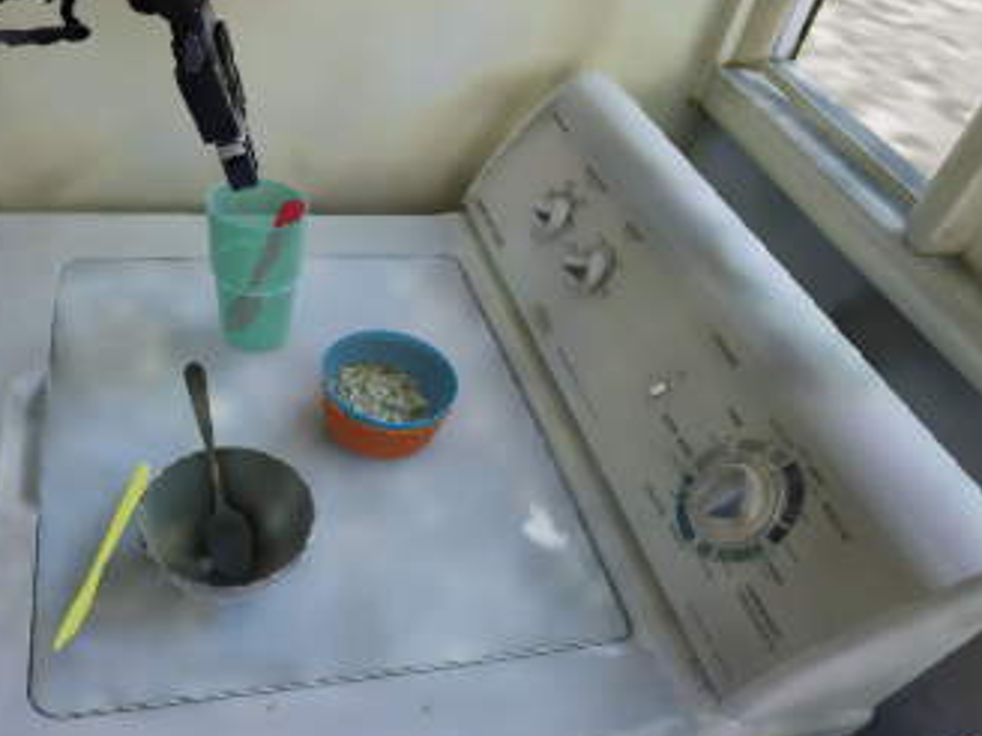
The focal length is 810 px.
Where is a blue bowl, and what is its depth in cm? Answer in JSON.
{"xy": [444, 390], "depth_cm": 71.5}
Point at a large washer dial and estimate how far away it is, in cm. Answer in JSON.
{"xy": [740, 492], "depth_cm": 57.1}
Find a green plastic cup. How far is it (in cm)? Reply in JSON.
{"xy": [246, 249], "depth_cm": 67.2}
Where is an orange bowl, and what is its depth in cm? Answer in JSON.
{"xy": [369, 441], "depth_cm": 66.8}
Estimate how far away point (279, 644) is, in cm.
57.4
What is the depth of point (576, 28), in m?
0.918
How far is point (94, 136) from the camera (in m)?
0.894
